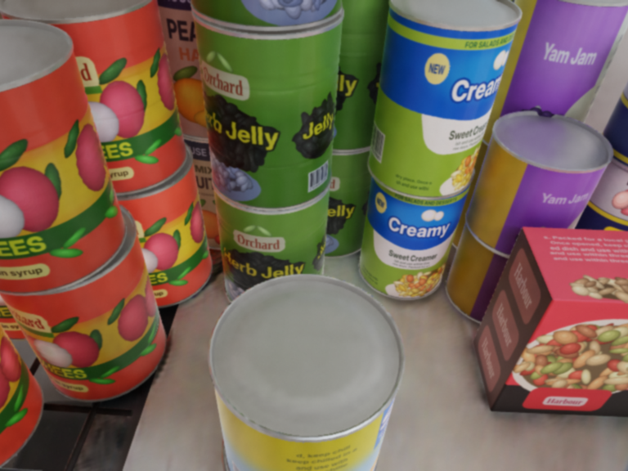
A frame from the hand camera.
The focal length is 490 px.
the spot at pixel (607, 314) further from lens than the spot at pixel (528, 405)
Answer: No.
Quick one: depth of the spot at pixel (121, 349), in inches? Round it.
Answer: 13 inches.
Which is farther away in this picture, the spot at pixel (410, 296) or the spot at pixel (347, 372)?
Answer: The spot at pixel (410, 296).
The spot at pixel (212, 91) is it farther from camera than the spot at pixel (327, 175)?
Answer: No.
